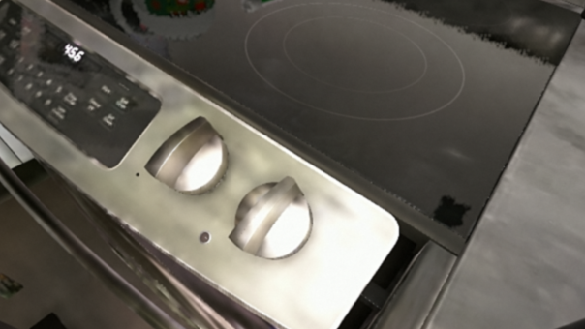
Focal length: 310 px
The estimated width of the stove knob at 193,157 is 53 millimeters.
